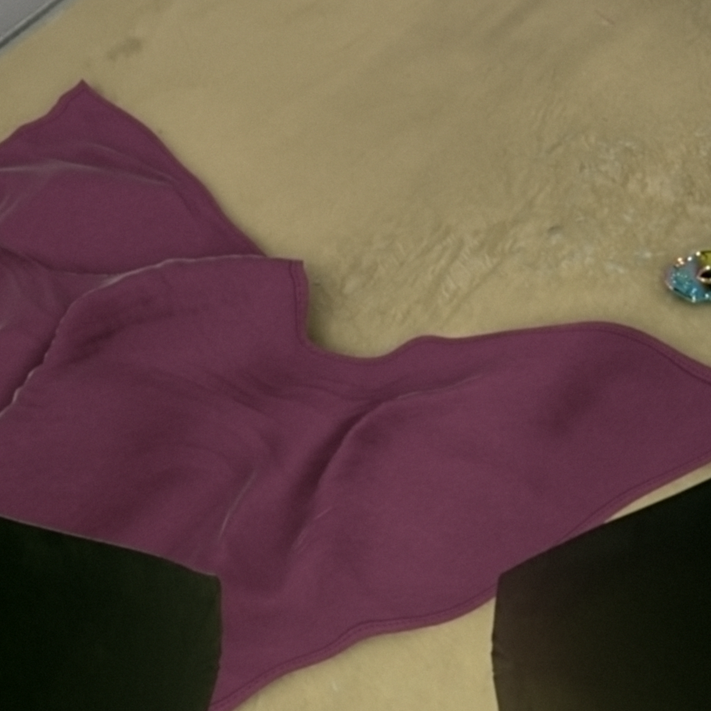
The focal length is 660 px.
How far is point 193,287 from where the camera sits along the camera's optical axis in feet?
0.92

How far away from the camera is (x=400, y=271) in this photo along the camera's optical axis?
12.16 inches

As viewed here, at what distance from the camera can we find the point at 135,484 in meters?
0.27

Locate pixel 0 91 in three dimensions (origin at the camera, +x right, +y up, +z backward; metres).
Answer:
(-0.213, 0.159, -0.406)

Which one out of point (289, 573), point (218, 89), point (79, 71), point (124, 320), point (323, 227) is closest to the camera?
point (289, 573)

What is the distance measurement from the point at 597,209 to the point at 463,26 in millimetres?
145

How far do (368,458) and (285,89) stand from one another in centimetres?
22.0

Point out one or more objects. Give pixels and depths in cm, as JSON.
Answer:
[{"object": "iridescent rainbow spoon", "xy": [690, 281], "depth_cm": 27.8}]

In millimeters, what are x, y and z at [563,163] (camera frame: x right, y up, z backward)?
(102, 94, -320)

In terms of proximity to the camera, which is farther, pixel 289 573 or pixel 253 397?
pixel 253 397

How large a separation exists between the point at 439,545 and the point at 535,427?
0.06 metres

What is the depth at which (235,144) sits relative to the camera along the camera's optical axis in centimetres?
35.9

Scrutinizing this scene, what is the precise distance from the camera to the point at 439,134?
13.39 inches

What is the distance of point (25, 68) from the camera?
0.41 m

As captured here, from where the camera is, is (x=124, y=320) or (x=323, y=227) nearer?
(x=124, y=320)

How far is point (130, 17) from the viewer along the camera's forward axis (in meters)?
0.42

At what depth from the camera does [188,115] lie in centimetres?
37.4

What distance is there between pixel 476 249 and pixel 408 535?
135mm
